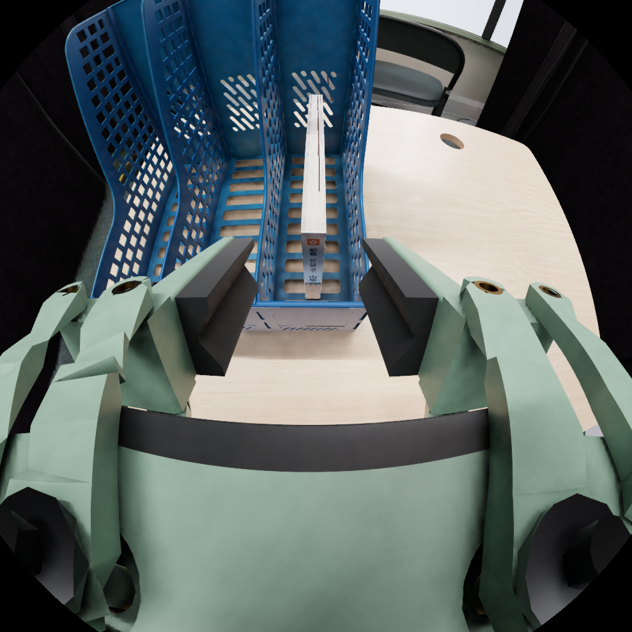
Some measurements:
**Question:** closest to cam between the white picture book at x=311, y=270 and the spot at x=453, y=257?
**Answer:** For the white picture book at x=311, y=270 versus the spot at x=453, y=257, closer to the camera is the white picture book at x=311, y=270.

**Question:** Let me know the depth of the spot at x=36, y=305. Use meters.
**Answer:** From the viewpoint of this photo, the spot at x=36, y=305 is 0.705 metres away.

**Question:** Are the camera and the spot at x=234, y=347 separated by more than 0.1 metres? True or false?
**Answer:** False

